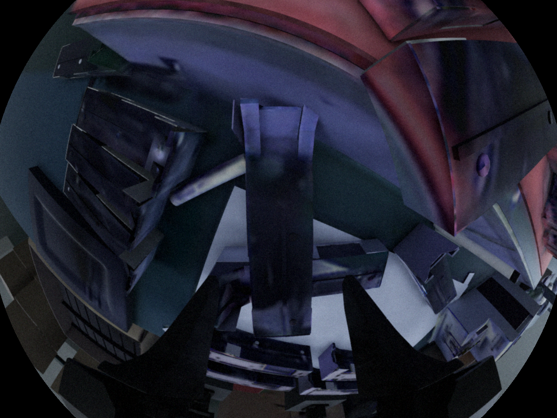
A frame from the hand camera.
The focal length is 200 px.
**From the camera's viewpoint, is the spot at 377,358 closer in than the spot at 213,116? Write 1 for yes and 0 for no.**
1

**Depth to the spot at 181,294, please.**
21.8cm.

**how far away is the spot at 80,249 from the camera in this shot**
18.6cm.

**Is the spot at 216,190 further away from the camera than the spot at 148,191? Write 1 for yes and 0 for no.**
1

**depth of the spot at 298,311**
13.5cm.

**Tell me how far it is between the spot at 298,311 and the spot at 216,190.**
12.3cm.

**Let me check the distance from the spot at 181,294 to the spot at 377,358.**
23.2cm.

